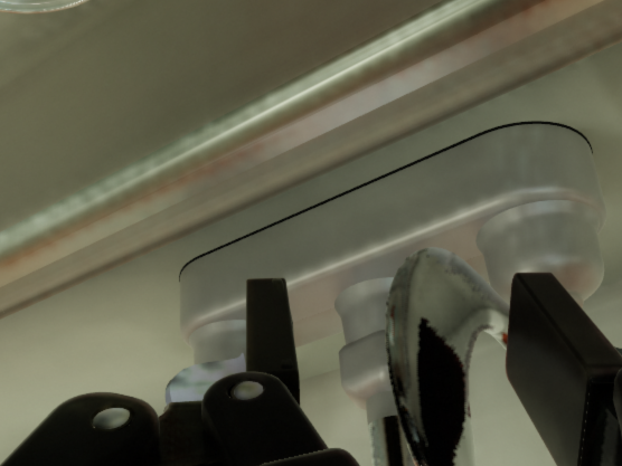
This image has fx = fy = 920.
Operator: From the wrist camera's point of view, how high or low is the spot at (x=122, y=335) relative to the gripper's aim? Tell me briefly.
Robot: 8.3cm down.
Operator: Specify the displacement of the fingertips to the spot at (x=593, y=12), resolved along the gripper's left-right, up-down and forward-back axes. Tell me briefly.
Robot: Travel 4.9cm right, 5.0cm up and 4.9cm forward.
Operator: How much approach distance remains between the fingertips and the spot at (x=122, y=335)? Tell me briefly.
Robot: It's 15.7cm.
